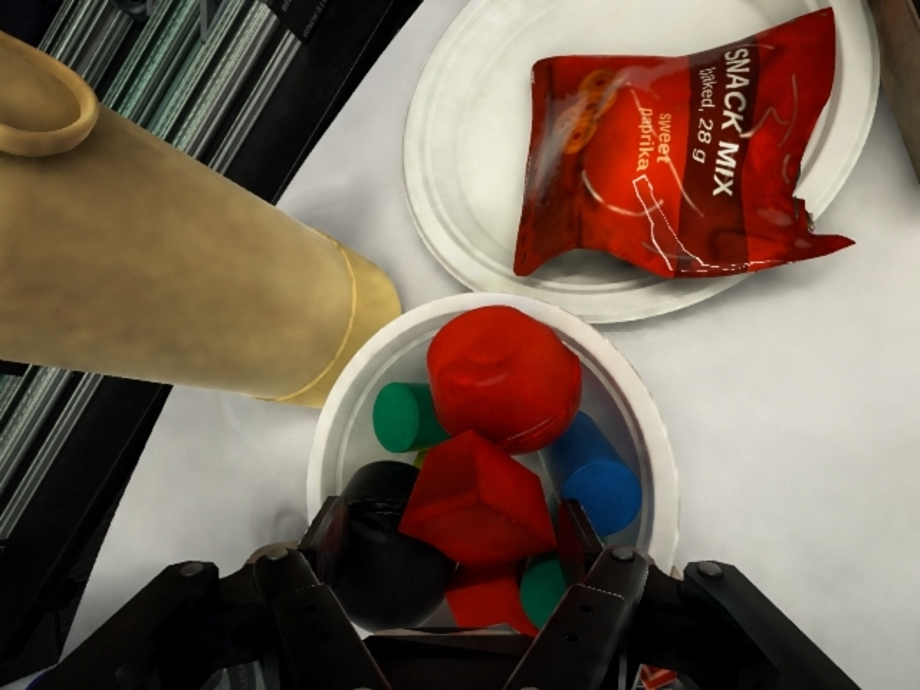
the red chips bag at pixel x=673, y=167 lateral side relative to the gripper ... right
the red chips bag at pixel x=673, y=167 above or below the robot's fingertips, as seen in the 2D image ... above
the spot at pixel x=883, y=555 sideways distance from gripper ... right 6.3 inches
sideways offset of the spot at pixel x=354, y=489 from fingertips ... left 1.5 inches
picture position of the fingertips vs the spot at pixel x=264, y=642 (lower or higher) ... higher
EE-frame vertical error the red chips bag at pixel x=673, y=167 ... up 4.8 inches
